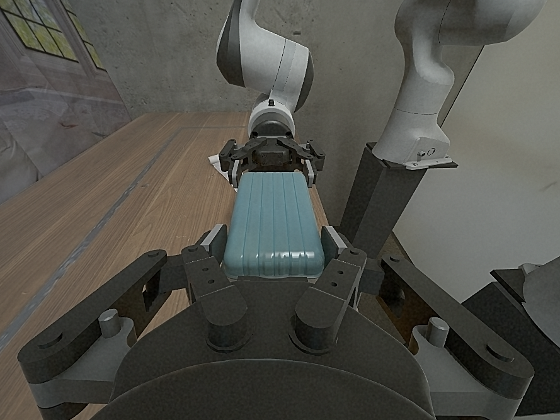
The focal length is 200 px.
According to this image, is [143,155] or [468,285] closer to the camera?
[143,155]

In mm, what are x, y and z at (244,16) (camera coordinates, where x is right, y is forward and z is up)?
(-58, 297, 307)

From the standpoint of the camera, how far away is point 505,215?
80.9cm

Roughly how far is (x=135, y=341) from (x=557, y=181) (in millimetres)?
1111

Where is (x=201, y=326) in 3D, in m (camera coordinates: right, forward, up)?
(-0.025, 0.063, -0.036)

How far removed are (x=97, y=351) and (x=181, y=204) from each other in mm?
427

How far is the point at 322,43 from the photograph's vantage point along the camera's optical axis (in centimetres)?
82.9

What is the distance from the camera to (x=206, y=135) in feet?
2.459

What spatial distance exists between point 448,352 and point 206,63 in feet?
3.644

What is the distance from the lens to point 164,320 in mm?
270

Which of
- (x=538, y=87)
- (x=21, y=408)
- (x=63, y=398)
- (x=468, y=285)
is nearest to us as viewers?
(x=63, y=398)

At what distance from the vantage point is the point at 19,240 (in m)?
0.356

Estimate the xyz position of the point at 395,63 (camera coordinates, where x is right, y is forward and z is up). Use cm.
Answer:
(52.2, 90.1, 67.6)

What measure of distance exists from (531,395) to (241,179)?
485 mm

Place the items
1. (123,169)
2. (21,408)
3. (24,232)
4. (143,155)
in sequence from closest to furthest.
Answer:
(21,408)
(24,232)
(123,169)
(143,155)

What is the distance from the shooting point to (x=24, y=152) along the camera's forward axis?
1.540ft

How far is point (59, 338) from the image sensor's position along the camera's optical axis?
0.180 ft

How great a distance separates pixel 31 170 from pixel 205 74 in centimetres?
71.4

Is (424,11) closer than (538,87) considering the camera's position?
Yes

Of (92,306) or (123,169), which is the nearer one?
(92,306)

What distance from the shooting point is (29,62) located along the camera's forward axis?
1.529 ft

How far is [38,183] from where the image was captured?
0.489 metres

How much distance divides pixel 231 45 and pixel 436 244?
1.320 meters
